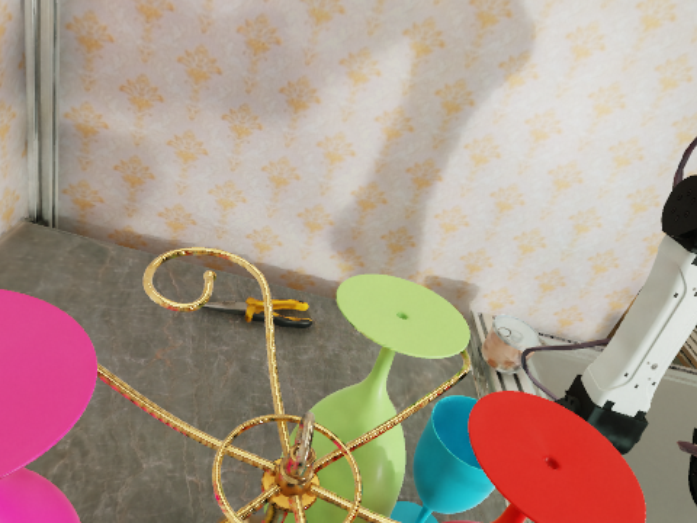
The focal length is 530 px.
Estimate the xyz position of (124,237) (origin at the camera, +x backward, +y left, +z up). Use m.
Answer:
(-0.887, 0.368, 0.039)

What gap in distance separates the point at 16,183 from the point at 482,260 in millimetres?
725

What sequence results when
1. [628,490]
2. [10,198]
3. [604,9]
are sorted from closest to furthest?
[628,490] < [604,9] < [10,198]

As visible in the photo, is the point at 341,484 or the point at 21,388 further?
the point at 341,484

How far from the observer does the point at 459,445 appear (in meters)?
0.525

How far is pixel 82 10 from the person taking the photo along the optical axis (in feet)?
2.324

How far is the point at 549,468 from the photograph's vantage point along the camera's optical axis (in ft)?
0.695

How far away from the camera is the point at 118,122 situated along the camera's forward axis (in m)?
0.787

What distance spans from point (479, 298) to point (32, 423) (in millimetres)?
864

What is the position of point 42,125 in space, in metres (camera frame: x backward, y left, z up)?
(-0.751, 0.422, 0.188)

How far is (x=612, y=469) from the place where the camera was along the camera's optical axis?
21.9cm

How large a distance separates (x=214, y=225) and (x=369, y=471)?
0.646 metres

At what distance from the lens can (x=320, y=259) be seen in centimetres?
90.8

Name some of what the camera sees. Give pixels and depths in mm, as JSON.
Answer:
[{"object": "wine glass rack", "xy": [283, 478], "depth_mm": 194}, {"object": "short cylinder", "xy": [503, 339], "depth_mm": 798}, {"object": "green wine glass", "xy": [414, 330], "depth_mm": 275}, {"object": "red wine glass", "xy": [572, 467], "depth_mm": 216}]

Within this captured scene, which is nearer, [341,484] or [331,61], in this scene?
[341,484]

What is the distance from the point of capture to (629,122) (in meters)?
0.777

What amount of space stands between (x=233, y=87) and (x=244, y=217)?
0.673 ft

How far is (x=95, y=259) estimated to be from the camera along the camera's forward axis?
30.49 inches
